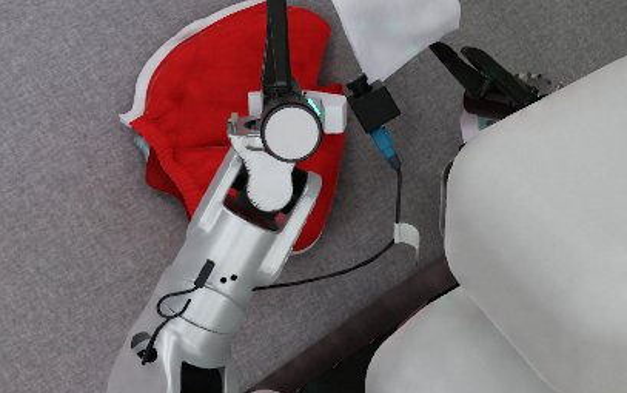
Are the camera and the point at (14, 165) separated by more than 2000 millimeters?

No

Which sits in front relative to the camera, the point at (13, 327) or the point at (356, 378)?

The point at (13, 327), it seems.

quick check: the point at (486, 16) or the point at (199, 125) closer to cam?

The point at (199, 125), it seems.

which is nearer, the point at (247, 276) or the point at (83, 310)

I'd say the point at (247, 276).

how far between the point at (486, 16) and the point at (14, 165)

approx 570 millimeters

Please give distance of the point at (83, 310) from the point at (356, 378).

It's about 410 millimeters.

